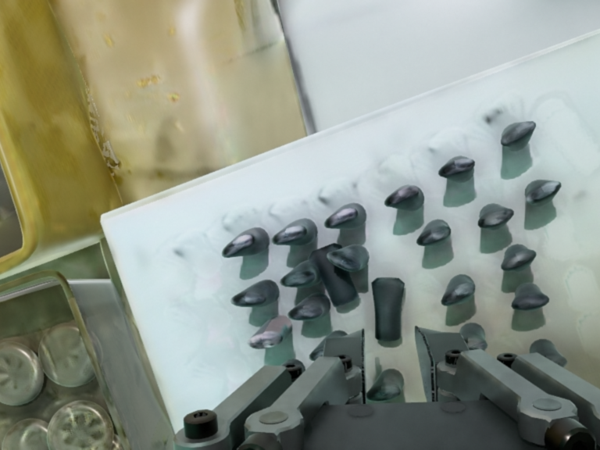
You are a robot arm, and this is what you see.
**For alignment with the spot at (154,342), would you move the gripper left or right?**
left

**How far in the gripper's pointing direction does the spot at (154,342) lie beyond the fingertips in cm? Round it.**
5

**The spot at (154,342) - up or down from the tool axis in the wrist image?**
down

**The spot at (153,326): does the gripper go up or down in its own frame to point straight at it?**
down

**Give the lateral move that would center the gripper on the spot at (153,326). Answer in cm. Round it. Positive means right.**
-10

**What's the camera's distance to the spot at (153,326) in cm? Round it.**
28

